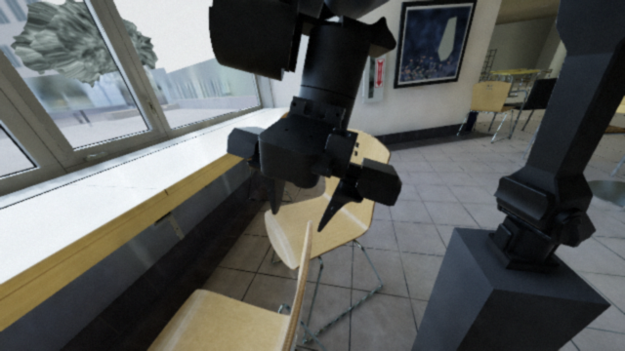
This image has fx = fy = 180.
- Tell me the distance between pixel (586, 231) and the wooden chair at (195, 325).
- about 0.850 m
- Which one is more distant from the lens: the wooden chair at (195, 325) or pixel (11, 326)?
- pixel (11, 326)
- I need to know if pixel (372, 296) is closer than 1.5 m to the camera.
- yep
